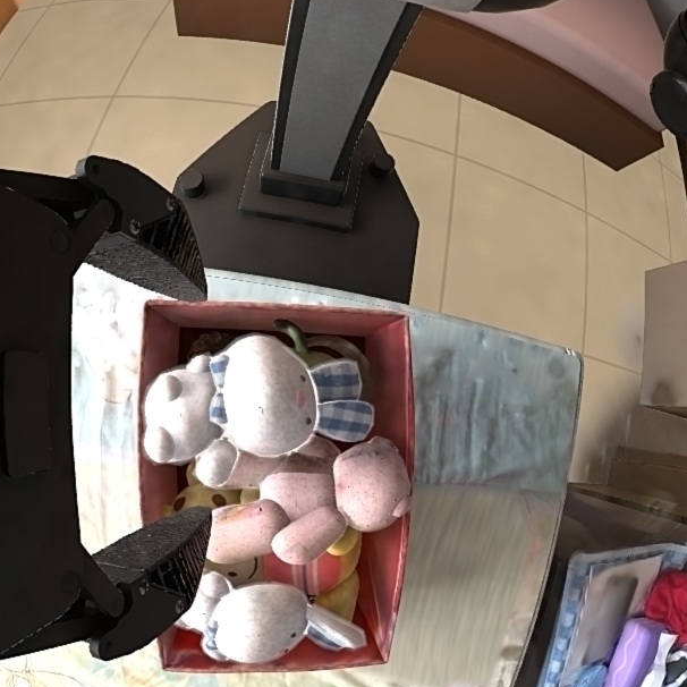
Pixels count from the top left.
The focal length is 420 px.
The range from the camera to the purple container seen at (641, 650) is 41 centimeters.
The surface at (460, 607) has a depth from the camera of 42 centimeters.
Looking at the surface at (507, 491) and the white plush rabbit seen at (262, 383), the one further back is the surface at (507, 491).
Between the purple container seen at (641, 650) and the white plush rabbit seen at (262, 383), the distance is 70 centimeters.
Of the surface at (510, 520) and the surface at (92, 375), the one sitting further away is the surface at (510, 520).
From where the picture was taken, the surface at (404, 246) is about 96 centimeters away.
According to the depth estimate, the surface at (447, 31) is 111 centimeters from the camera.
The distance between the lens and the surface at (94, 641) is 8 centimeters.
